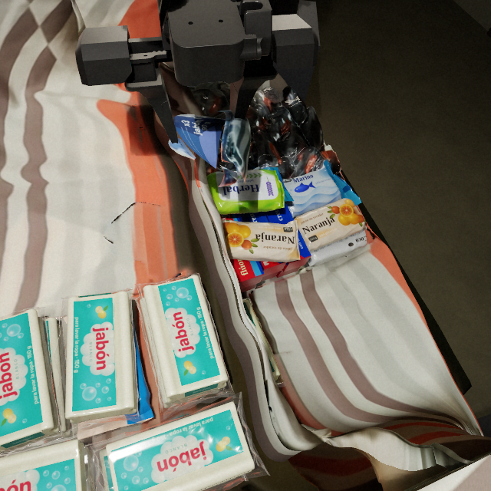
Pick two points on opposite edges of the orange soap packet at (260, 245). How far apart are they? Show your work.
True size ≈ 5.2 cm
Edge pixels: (260, 222), (260, 260)
Size in the image = 260 − 222 = 38 px
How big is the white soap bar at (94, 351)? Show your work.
True size ≈ 11.7 cm
Edge pixels: (90, 294), (100, 425)
Size in the image = √((100 − 90)² + (425 − 294)²) = 131 px
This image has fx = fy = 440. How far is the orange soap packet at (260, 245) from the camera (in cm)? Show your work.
Distance from the camera = focal length × true size / size in the image = 440 × 5.2 / 38 = 60.2 cm
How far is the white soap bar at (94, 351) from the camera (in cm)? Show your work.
Distance from the camera = focal length × true size / size in the image = 440 × 11.7 / 131 = 39.3 cm
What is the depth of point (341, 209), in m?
0.658
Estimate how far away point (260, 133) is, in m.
0.687
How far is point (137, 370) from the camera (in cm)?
41.8
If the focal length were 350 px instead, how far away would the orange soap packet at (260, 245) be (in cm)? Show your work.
Distance from the camera = focal length × true size / size in the image = 350 × 5.2 / 38 = 47.9 cm
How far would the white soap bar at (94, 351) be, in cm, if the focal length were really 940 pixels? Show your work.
Distance from the camera = focal length × true size / size in the image = 940 × 11.7 / 131 = 84.0 cm
